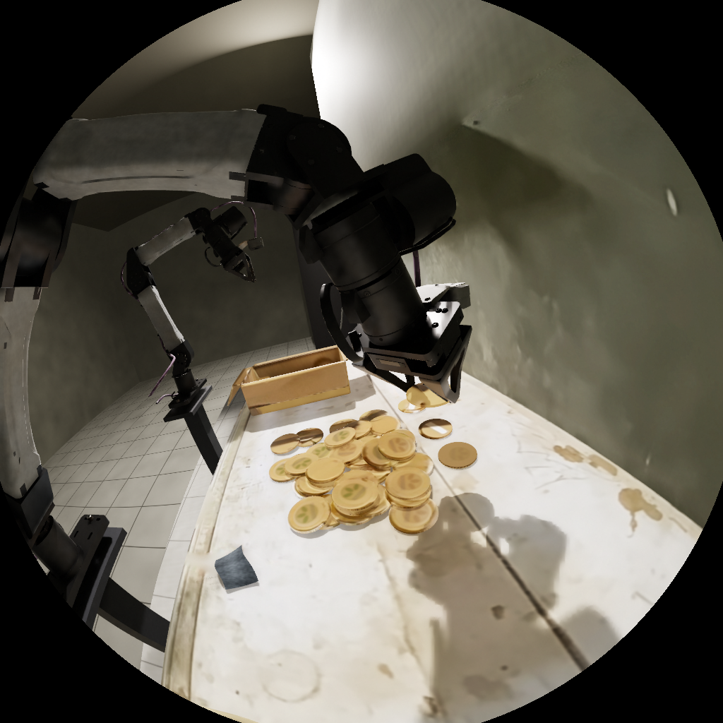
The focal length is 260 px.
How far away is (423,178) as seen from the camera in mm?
176

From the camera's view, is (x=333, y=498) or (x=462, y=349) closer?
(x=462, y=349)

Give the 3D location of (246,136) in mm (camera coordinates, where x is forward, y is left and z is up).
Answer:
(107, 69, 136)

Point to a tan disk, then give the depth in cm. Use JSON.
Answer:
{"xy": [292, 464], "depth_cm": 35.6}

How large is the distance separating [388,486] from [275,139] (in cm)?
34.3

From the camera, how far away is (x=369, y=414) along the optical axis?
476 millimetres

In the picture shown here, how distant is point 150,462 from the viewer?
4.352 ft

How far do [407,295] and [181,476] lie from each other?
5.450ft

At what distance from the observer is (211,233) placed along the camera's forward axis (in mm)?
591

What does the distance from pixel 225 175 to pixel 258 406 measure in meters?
0.443

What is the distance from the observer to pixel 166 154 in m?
0.093

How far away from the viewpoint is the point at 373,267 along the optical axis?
0.172 m

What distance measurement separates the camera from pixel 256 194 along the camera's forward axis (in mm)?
162

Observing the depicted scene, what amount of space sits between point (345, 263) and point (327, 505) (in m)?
0.255

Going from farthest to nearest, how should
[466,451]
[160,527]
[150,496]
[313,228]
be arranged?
[150,496]
[160,527]
[466,451]
[313,228]

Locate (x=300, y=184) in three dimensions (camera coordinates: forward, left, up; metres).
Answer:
(0.133, 0.038, 0.109)

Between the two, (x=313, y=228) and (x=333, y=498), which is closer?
(x=313, y=228)

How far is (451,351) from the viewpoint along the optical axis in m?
0.200
